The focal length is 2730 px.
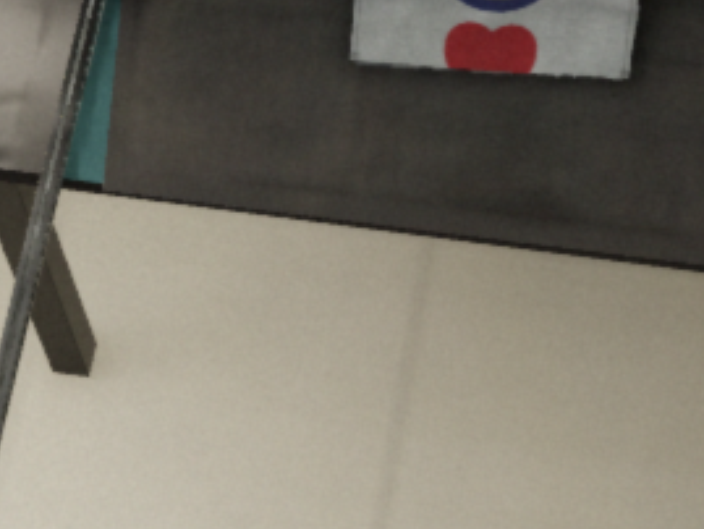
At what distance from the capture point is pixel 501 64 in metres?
2.90

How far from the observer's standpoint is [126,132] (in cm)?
290.9

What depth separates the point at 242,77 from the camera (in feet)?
9.61

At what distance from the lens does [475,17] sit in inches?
114.99

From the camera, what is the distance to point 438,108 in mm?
2898

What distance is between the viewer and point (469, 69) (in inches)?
114.38

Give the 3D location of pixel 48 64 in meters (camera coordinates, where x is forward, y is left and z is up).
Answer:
(2.953, 0.328, 0.217)

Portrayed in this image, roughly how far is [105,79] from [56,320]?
0.56 meters

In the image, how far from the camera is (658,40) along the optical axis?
291.7 cm

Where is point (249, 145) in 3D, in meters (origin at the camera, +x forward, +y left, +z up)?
(2.894, 0.108, 0.126)

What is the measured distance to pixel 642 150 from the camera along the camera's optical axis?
286.2cm

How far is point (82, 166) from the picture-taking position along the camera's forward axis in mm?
2896

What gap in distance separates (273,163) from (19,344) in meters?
0.33

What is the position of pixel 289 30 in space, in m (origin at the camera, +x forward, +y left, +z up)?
(2.951, 0.068, 0.253)
